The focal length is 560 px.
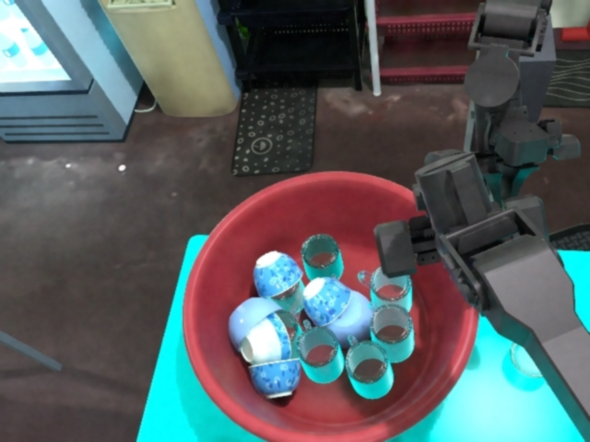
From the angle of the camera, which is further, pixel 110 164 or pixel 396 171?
pixel 110 164

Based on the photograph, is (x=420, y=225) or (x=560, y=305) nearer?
(x=560, y=305)

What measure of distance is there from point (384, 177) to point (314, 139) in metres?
0.301

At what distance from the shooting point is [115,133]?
2.095 meters

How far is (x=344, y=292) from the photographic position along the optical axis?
880 millimetres

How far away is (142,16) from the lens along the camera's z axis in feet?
5.732

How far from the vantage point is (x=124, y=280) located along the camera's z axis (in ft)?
6.034

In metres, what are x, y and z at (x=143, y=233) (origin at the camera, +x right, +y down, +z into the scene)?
(-0.518, 0.043, 1.922)

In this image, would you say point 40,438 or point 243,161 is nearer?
point 40,438

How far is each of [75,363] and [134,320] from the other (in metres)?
0.213

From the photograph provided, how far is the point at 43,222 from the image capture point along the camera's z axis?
2.021 meters

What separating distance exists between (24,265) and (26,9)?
0.844 metres

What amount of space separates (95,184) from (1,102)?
1.426 ft

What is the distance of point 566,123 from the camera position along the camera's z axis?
1.852 meters

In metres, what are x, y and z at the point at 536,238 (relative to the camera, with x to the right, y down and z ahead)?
(0.199, 0.014, 0.463)

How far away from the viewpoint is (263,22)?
6.183 ft

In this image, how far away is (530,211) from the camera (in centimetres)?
61.2
